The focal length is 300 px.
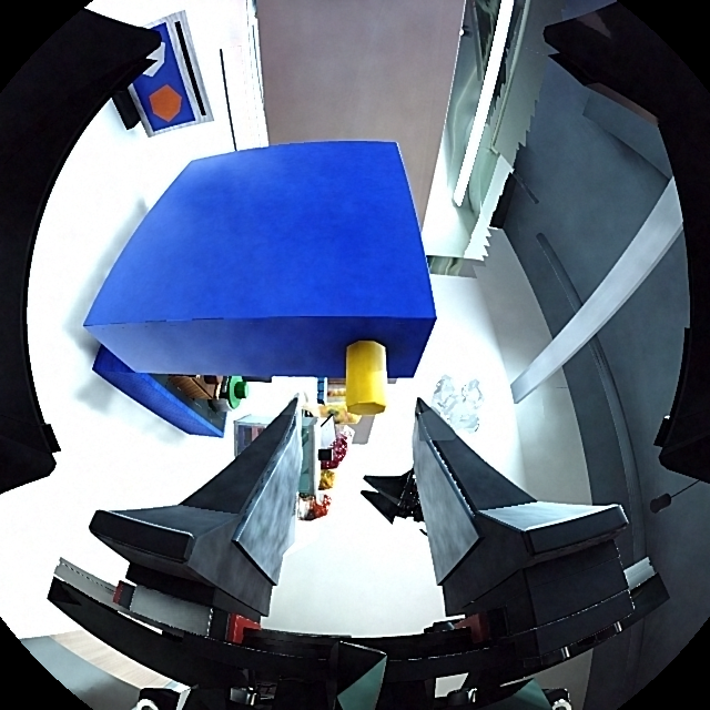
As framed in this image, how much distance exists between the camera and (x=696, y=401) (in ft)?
0.028

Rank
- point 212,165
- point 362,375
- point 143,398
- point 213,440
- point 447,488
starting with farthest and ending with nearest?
point 213,440 > point 143,398 > point 212,165 > point 362,375 > point 447,488

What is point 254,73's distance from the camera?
35.1 cm

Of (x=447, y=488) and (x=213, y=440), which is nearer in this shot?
(x=447, y=488)

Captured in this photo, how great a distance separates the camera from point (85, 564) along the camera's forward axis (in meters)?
0.114

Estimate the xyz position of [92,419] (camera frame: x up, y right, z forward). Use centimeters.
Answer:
(-4.6, -18.5, 15.4)

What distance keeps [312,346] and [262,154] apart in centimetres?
16.0

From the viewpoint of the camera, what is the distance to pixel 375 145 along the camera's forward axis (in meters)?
0.184

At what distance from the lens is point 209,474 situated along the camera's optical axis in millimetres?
348

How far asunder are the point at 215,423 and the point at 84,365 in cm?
15.4

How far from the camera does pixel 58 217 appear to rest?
4.22 inches

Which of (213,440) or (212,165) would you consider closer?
(212,165)

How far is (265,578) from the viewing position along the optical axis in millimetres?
70

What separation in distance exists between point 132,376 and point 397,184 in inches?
8.03

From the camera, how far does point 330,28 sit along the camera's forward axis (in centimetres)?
27.6

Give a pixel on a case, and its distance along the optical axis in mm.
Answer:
(326, 240), 129 mm

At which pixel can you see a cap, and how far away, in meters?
(235, 395), 0.280 meters

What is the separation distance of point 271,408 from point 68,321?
594 mm

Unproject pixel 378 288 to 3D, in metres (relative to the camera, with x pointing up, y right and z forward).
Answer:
(0.025, 0.009, 0.115)
